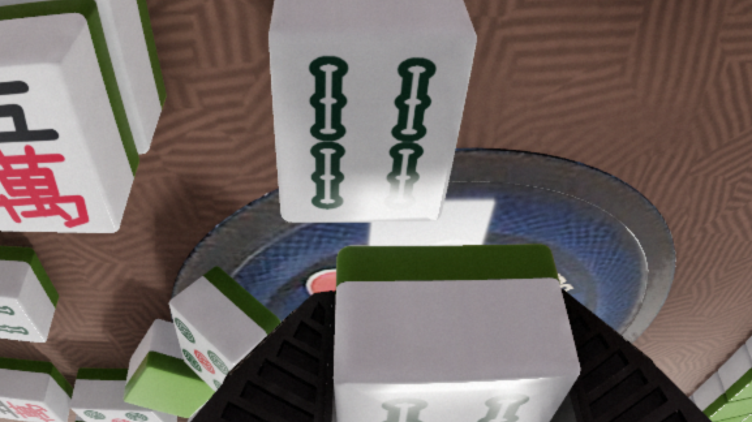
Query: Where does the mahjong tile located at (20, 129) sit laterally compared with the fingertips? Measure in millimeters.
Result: Left by 83mm.
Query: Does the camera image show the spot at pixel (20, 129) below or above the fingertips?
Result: Above.
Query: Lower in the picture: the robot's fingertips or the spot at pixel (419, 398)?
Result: The spot at pixel (419, 398).
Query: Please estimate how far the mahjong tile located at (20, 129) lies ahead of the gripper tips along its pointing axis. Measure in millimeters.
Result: 22mm.
